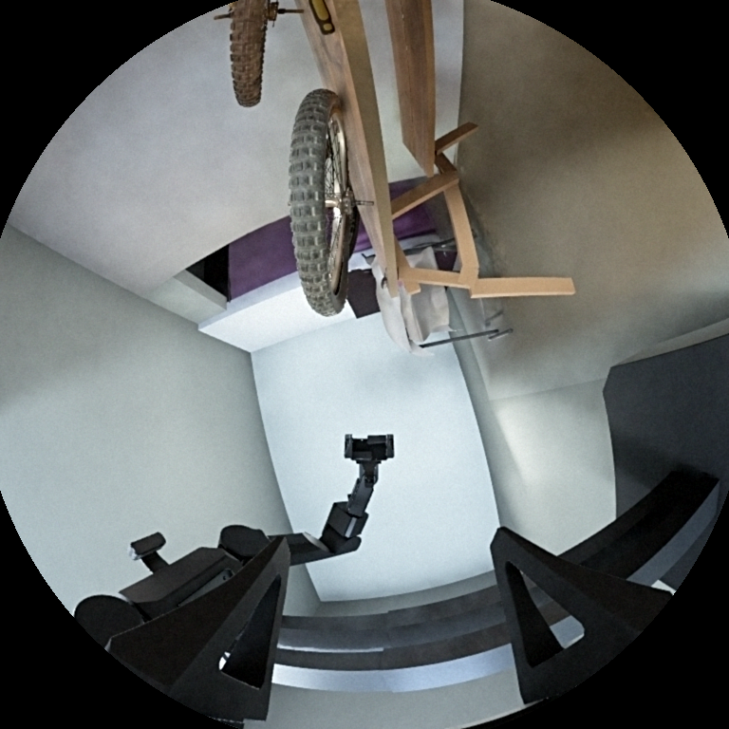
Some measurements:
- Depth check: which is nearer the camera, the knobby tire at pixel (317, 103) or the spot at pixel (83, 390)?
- The knobby tire at pixel (317, 103) is closer.
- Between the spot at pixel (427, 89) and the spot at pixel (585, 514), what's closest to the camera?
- Going with the spot at pixel (427, 89).
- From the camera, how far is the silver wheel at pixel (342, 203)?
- It's 470 millimeters away.
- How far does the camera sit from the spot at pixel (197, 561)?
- Close to 354 millimeters.
